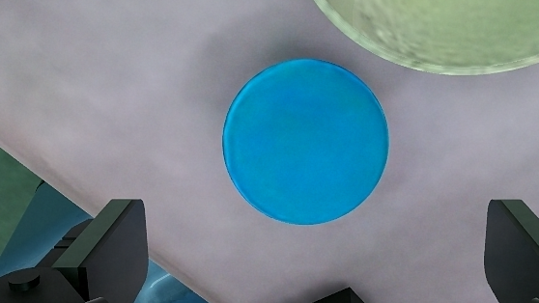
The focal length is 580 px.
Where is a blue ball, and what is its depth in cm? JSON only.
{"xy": [326, 153], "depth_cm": 19.6}
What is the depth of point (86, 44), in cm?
23.9
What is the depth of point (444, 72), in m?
0.185
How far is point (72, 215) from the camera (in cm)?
81.3
